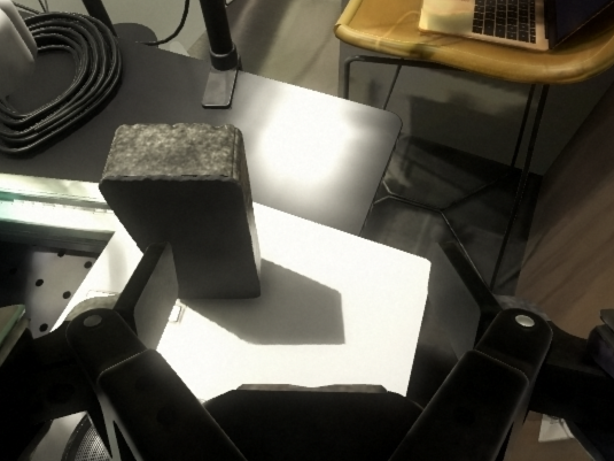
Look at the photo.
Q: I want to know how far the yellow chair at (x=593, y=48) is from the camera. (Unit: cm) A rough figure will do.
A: 67cm
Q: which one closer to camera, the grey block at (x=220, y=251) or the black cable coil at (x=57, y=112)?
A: the grey block
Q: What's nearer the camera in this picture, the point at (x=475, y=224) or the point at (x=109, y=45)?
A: the point at (x=109, y=45)
